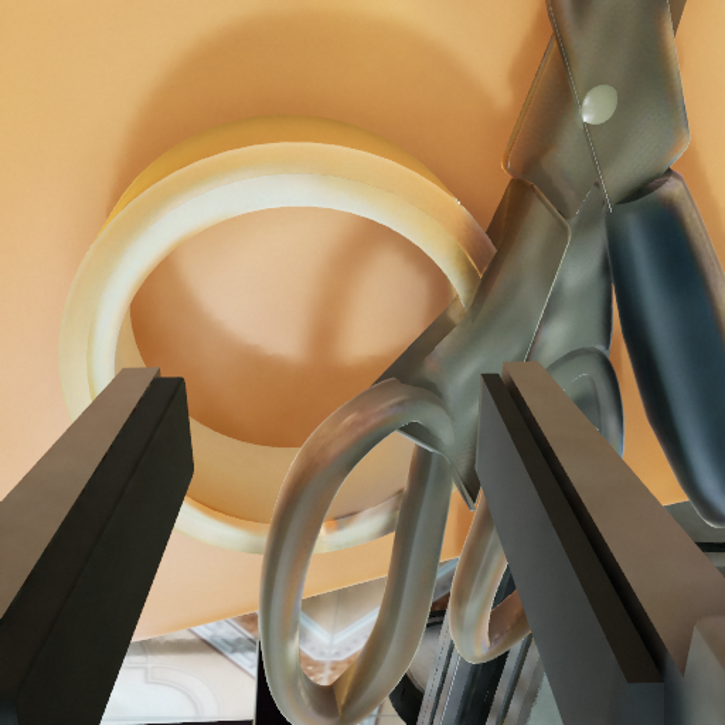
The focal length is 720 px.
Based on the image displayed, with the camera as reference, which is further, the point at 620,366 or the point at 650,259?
the point at 620,366

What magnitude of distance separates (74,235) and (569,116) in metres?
0.11

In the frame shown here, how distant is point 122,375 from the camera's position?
78 millimetres

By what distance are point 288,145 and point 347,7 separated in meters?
0.04

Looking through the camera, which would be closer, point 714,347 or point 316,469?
point 316,469

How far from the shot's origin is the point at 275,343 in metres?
0.17

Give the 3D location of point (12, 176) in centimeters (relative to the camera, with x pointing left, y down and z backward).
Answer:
(7.4, -3.9, -15.1)

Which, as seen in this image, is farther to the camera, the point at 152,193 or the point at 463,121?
the point at 463,121

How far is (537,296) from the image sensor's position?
0.471 ft

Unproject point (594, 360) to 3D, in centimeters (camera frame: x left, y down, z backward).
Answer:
(-5.4, 0.0, -16.6)

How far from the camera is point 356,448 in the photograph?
0.438ft

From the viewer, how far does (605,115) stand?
138mm

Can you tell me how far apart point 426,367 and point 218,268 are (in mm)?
57

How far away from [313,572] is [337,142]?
5.26 inches

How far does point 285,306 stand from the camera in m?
0.17

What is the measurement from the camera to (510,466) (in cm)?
6.6

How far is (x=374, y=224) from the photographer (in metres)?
0.16
